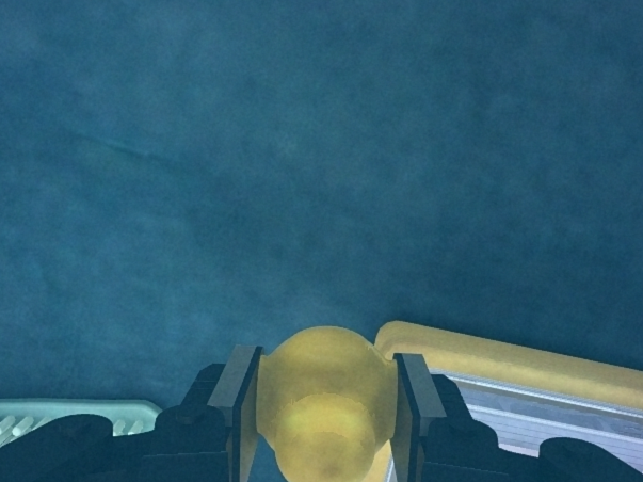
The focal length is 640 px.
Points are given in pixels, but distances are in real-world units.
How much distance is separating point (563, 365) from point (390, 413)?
11.1 cm

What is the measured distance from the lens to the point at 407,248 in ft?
0.785

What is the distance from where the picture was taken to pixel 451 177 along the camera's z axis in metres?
0.234

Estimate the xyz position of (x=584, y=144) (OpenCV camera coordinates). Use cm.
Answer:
(9.6, -3.5, 23.1)

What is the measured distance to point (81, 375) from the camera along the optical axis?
251 mm

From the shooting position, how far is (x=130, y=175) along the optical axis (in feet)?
0.777

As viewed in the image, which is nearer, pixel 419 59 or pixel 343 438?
pixel 343 438

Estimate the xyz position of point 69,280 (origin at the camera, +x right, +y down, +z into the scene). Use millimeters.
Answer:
(-96, 15, 244)

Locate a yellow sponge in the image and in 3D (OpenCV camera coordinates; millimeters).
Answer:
(422,340), at (35, 35, 223)

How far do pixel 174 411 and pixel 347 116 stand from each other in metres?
0.143

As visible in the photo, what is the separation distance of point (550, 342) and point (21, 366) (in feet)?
0.675

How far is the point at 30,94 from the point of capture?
0.762 feet

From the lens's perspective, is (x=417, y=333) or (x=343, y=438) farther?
(x=417, y=333)

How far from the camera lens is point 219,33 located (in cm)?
22.7

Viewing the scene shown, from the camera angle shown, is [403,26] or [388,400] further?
[403,26]

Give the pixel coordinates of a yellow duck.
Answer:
(335,400)

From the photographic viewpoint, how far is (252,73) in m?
0.229

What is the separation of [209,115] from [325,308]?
0.084m

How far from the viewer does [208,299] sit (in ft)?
0.802
